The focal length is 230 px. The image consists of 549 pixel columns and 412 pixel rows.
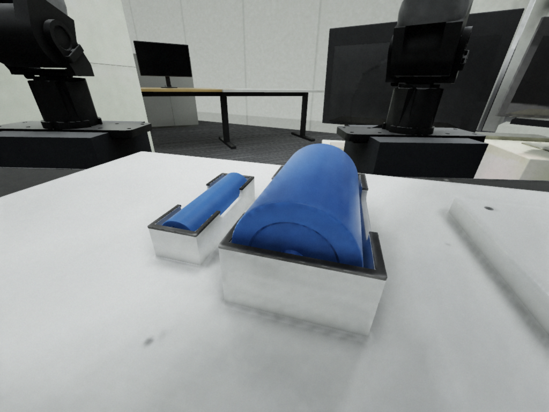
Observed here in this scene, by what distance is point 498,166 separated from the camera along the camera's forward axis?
109.0 cm

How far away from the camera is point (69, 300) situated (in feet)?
0.217

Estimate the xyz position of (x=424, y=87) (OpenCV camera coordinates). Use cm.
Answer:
(19.8, -15.6, 30.7)

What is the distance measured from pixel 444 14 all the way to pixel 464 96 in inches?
32.28

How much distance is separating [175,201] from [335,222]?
0.320 ft

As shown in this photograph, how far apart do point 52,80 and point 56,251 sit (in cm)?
34.8

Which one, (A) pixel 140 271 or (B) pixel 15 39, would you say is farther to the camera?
(B) pixel 15 39

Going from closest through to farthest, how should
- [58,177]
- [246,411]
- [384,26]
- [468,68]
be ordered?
1. [246,411]
2. [58,177]
3. [468,68]
4. [384,26]

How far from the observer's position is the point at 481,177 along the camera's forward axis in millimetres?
1197

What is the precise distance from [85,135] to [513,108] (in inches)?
62.07

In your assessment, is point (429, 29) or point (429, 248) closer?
point (429, 248)

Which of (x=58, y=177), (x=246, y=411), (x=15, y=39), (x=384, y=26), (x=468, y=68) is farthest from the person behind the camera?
(x=384, y=26)

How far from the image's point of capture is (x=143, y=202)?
0.394 feet

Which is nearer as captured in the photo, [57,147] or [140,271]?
[140,271]

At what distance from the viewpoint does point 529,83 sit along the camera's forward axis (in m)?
1.007

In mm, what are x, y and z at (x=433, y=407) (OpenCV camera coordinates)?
(31, 39, 45)

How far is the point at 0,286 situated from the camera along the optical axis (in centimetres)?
7.0

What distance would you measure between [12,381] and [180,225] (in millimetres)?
47

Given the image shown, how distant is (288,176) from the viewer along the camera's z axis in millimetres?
65

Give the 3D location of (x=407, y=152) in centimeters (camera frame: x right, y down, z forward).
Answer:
(17.1, -7.0, 30.1)

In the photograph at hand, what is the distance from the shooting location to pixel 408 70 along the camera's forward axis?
0.979 ft

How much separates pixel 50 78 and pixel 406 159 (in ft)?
1.546

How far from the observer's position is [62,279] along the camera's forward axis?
0.073 meters
